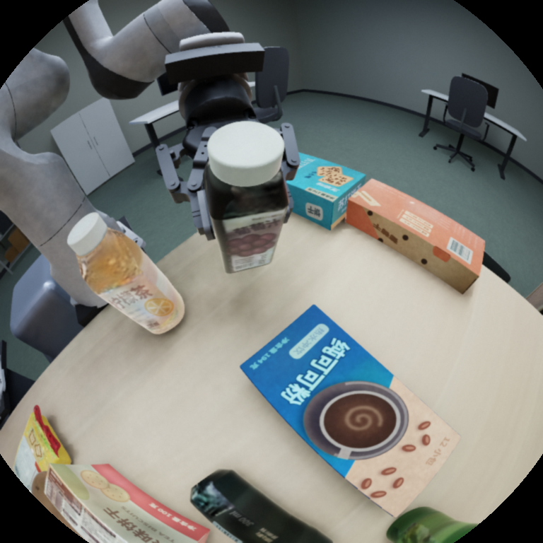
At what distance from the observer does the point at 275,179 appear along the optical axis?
12.5 centimetres

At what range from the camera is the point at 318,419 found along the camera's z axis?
0.152m

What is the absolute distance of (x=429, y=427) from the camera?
12.7 centimetres

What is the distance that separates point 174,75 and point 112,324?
1.093 ft

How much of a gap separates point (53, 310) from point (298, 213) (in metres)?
0.582

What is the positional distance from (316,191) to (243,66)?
20.0cm

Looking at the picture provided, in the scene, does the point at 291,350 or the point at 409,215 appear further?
the point at 409,215

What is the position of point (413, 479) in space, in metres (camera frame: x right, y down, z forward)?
(0.118, 0.172, 0.102)

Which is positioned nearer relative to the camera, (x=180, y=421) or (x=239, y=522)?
(x=239, y=522)

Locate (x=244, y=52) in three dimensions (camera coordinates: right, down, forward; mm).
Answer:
(-24, -195, 133)

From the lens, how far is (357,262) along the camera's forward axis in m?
0.298

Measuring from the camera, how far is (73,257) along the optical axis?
22.5cm

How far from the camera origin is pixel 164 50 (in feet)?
0.471

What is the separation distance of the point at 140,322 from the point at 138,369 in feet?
0.232

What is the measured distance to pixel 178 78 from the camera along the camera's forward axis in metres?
0.141

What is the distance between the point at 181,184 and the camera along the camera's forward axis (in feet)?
0.559

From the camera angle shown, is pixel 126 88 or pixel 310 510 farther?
pixel 126 88
